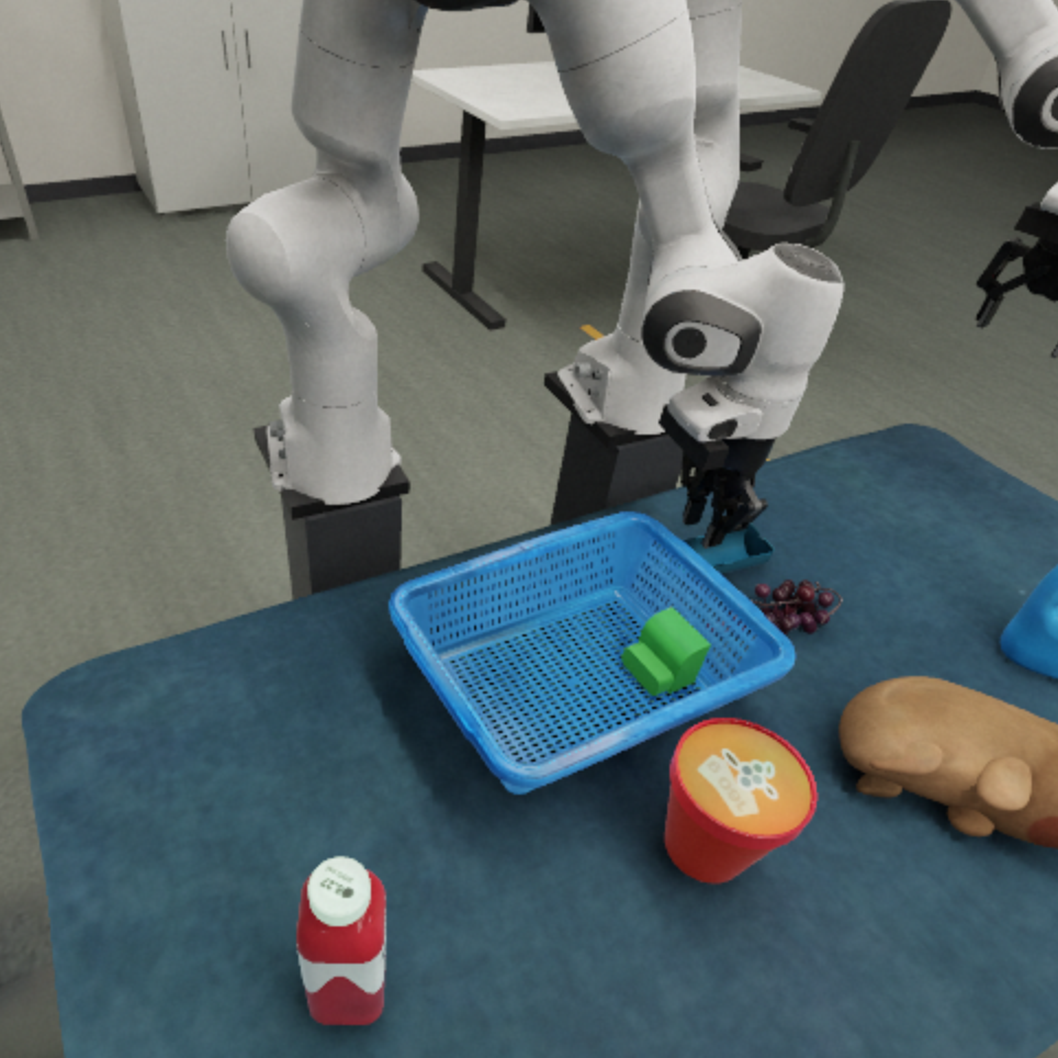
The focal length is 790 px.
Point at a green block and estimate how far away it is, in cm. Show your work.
Location: (677, 648)
Endpoints: (640, 682), (694, 628)
Apparent size = sqrt((694 - 640)**2 + (682 - 628)**2) = 76 px
Physical size ~ 8.3 cm
Depth = focal length * physical size / apparent size = 790 * 8.3 / 76 = 86.3 cm
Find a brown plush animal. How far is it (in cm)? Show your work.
Location: (879, 725)
Endpoints: (967, 833), (1016, 707)
Apparent size = sqrt((1016 - 967)**2 + (833 - 707)**2) = 135 px
Physical size ~ 13.4 cm
Depth = focal length * physical size / apparent size = 790 * 13.4 / 135 = 78.4 cm
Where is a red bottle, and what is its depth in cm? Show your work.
Location: (356, 966)
Endpoints: (296, 947), (386, 947)
Apparent size = 386 - 296 = 90 px
Physical size ~ 6.0 cm
Depth = focal length * physical size / apparent size = 790 * 6.0 / 90 = 52.7 cm
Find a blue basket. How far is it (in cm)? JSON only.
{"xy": [521, 775], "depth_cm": 66.9}
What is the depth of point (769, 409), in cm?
80.5
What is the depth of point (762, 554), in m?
0.996
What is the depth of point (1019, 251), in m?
0.953
